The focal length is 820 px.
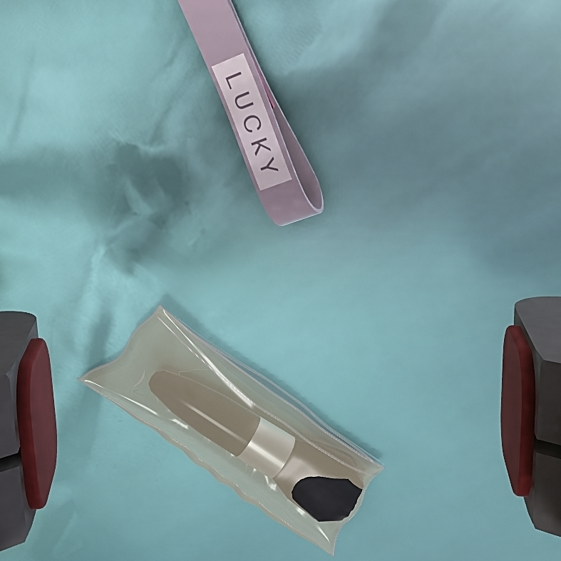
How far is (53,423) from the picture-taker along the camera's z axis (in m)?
0.182

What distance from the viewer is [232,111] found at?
26.1cm

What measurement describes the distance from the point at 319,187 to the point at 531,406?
14.6 centimetres

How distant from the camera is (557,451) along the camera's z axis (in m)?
0.153

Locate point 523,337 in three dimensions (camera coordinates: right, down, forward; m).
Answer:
(0.049, 0.011, 0.165)

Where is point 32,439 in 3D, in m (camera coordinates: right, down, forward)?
(-0.047, 0.030, 0.155)

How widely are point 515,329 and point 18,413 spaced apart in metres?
0.101

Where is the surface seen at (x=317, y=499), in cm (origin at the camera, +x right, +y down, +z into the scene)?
(1.5, 8.8, 33.1)

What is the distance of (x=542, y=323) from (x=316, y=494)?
0.184 meters

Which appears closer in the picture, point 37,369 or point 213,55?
point 37,369

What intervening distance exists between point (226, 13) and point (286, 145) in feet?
0.157

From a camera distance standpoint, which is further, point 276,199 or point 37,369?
point 276,199

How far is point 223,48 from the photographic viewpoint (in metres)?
0.255

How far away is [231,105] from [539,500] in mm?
158

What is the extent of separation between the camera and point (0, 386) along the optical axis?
148 mm

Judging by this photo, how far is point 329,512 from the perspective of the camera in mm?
331

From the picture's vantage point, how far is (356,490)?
33.6cm

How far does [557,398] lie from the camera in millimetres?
148

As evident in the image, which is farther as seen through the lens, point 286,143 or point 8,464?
point 286,143

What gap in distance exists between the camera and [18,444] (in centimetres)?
15.3

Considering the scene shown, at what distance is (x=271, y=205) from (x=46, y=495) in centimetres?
13.0
